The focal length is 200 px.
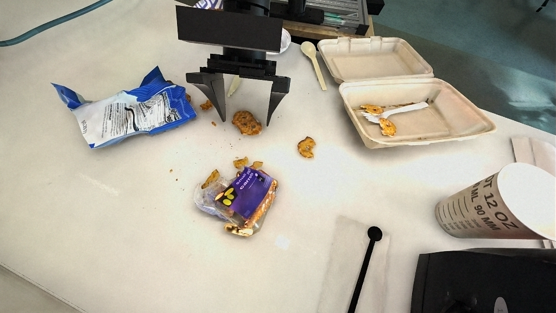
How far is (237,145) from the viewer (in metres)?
0.353

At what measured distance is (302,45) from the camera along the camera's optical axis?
47.9 cm

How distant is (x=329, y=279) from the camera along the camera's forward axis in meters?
0.271

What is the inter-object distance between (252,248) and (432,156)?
14.25 inches

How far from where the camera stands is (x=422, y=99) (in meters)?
0.436

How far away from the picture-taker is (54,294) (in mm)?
240

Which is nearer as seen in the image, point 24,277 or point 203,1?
point 24,277

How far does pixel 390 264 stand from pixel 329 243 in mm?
90

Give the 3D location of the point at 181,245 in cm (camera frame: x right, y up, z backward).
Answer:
(-13.2, -12.1, -27.6)

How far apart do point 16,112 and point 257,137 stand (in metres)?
0.412

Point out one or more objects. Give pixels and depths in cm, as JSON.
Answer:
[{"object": "white plastic fork", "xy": [388, 112], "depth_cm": 39.1}, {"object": "cookie", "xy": [239, 120], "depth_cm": 36.9}, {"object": "small snack bag", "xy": [242, 205], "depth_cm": 26.6}, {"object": "beige takeout clamshell container", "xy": [450, 115], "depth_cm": 39.9}, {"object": "paper cup", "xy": [509, 199], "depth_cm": 28.0}, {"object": "blue cable", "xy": [10, 42], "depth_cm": 36.1}]

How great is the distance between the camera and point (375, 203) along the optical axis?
1.072ft

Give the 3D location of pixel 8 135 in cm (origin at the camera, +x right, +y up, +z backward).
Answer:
(-43.2, 3.4, -32.5)

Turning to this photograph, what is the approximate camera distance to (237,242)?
0.284m

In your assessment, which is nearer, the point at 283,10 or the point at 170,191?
the point at 170,191

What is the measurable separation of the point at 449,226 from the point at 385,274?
12.5 cm

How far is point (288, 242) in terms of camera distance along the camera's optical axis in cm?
28.9

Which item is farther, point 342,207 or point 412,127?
point 412,127
